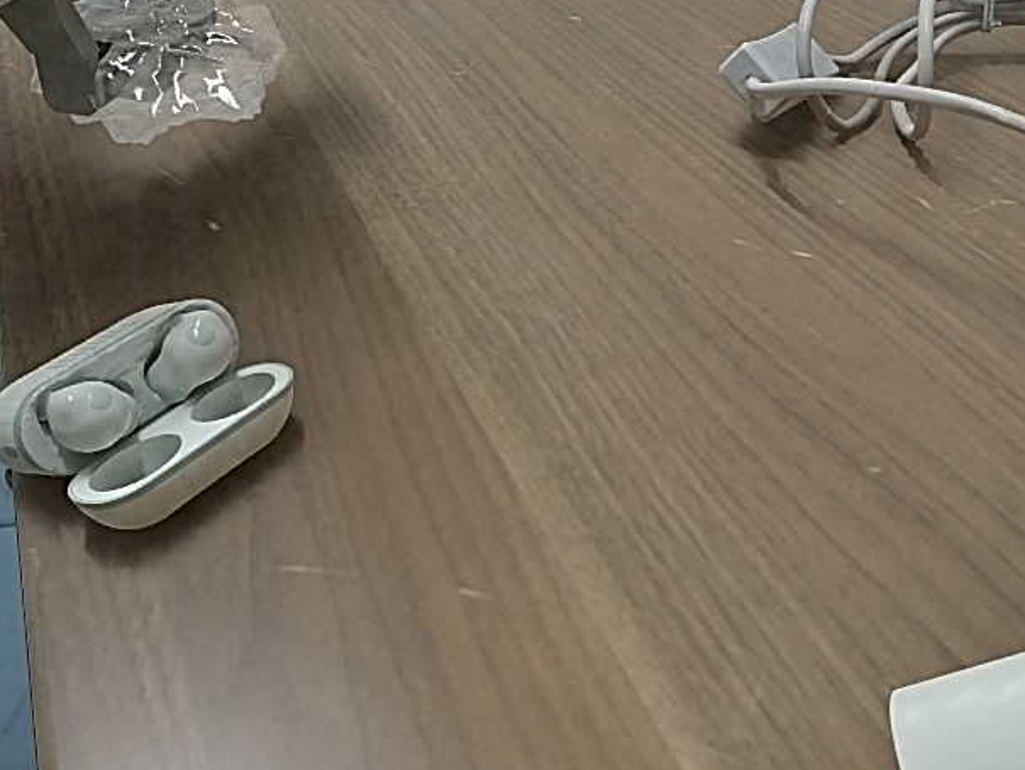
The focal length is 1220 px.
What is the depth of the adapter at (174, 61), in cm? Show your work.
Actual size: about 5.0 cm
Edge pixels: (100, 61), (279, 63)
Size in pixels = sqrt((279 - 100)^2 + (63 - 61)^2) = 179 px
Depth = focal length * actual size / size in pixels = 1220 * 5.0 / 179 = 34.1 cm
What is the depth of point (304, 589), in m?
0.255
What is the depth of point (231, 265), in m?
0.360
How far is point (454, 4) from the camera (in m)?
0.532
